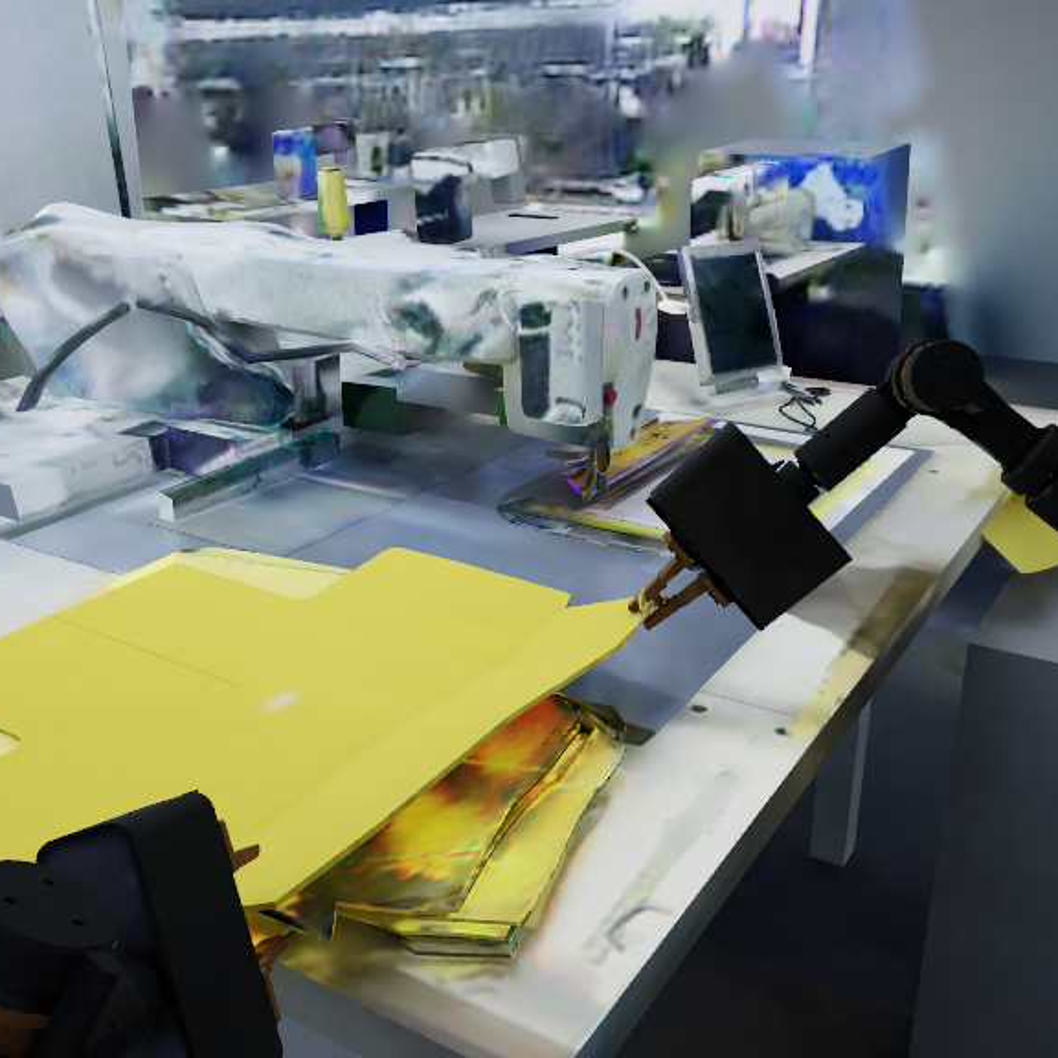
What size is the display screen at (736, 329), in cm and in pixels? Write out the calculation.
Real size ≈ 22.9 cm
Edges: (721, 242), (747, 389)
Size in the image = √((747 − 721)² + (389 − 242)²) = 149 px
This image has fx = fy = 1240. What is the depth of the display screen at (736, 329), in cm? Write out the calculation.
Distance from the camera = focal length × real size / size in the image = 1240 × 22.9 / 149 = 190.6 cm
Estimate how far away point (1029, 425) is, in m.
0.914
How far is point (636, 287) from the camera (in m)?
1.356
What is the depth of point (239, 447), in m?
1.544
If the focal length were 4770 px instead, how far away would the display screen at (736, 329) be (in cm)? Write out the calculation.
Distance from the camera = focal length × real size / size in the image = 4770 × 22.9 / 149 = 733.1 cm
